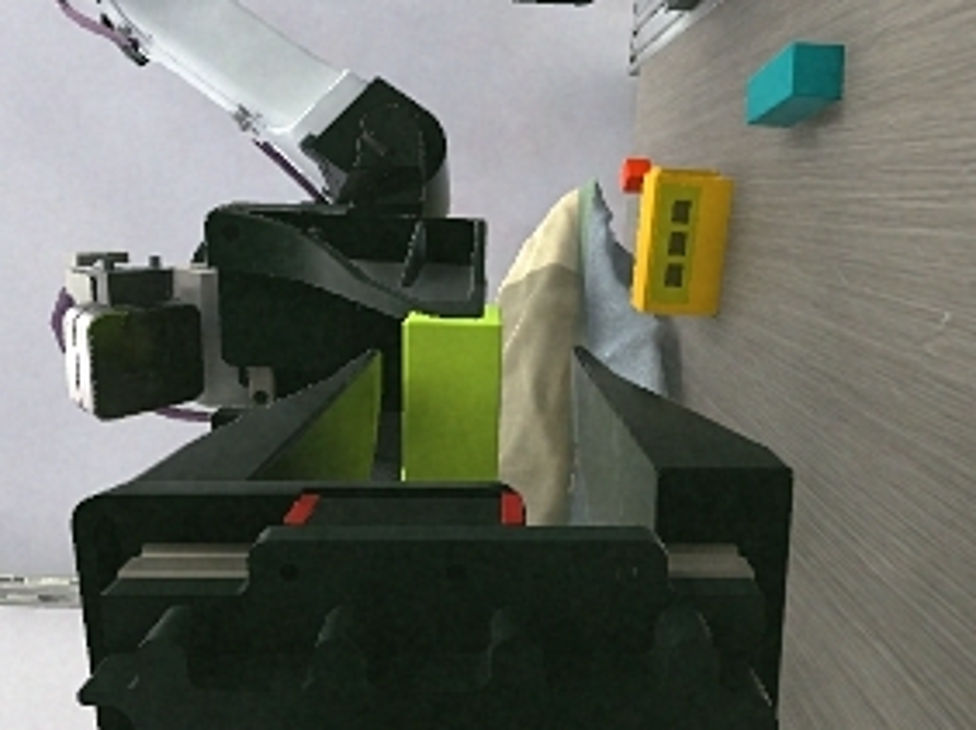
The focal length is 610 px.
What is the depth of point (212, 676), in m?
0.071
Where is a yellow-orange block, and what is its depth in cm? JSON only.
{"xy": [683, 247], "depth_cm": 42.0}
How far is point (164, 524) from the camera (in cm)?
8.4
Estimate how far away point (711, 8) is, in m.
0.479
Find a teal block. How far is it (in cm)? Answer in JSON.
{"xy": [780, 88], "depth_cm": 30.4}
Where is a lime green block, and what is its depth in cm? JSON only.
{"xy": [448, 382], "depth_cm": 15.1}
